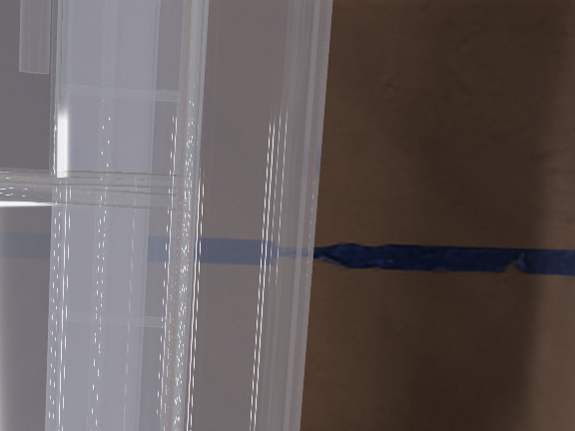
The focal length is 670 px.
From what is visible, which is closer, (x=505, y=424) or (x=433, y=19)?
(x=433, y=19)

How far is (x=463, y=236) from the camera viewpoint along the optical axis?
26.7 cm

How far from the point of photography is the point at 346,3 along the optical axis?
0.25m

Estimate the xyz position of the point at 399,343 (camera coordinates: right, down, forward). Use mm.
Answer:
(45, 52, 271)

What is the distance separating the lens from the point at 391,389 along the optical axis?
27.4 cm

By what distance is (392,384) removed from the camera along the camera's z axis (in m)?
0.27

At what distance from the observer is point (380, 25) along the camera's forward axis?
253 mm

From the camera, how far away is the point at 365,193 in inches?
10.30

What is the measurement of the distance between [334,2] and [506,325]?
14.5 cm

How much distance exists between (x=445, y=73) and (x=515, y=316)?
3.98 inches

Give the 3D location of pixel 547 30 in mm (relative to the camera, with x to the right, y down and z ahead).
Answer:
(98, -70, 258)

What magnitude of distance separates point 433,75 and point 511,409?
0.458 ft

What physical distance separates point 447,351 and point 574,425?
0.205 ft

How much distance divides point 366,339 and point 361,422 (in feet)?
0.12

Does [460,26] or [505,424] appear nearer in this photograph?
[460,26]

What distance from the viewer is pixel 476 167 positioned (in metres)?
0.26

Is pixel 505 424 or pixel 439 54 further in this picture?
pixel 505 424

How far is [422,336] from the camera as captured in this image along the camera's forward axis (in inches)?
10.68

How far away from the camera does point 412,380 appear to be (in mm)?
274

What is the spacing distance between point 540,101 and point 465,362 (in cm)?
10.7

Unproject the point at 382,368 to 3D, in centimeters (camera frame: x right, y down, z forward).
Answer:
(3.9, 6.2, 27.2)
